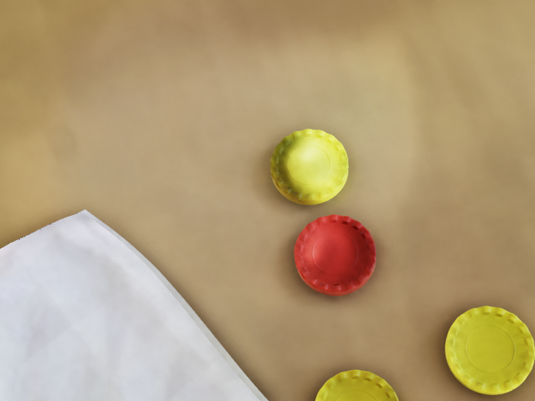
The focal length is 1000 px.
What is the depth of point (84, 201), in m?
0.411
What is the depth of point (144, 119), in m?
0.424
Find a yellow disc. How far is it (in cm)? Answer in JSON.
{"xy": [474, 347], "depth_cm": 36.0}
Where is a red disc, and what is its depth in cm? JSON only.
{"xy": [330, 249], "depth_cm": 38.3}
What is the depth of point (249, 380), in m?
0.362
